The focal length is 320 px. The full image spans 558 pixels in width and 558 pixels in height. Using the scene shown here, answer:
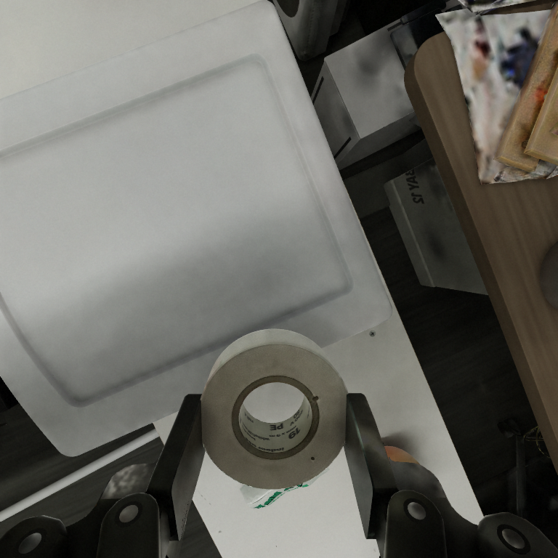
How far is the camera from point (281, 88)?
16.4 centimetres

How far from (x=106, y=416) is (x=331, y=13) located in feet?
3.79

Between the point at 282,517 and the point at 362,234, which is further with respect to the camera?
the point at 282,517

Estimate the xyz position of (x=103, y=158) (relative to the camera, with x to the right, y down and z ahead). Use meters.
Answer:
(-0.089, -0.061, 0.162)

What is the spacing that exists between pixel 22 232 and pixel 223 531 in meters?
0.37

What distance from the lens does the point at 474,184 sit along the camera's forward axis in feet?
1.41

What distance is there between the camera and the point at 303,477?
11.5cm

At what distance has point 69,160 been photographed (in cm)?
16.0

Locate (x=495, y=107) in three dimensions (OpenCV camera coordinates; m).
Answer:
(0.286, -0.226, 0.421)

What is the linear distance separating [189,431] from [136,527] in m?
0.03

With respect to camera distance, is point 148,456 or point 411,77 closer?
point 411,77

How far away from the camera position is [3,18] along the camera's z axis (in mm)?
309

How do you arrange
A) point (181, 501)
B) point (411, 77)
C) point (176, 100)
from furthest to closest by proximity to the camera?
point (411, 77)
point (176, 100)
point (181, 501)

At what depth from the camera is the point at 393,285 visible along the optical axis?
122.9 cm

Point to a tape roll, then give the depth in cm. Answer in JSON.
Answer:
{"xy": [274, 357], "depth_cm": 11.0}

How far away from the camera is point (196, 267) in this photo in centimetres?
16.9

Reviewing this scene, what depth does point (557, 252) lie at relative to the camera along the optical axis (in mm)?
429

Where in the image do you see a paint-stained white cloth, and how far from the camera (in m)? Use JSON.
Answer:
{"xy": [479, 45], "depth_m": 0.415}

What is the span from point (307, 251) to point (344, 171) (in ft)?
3.63
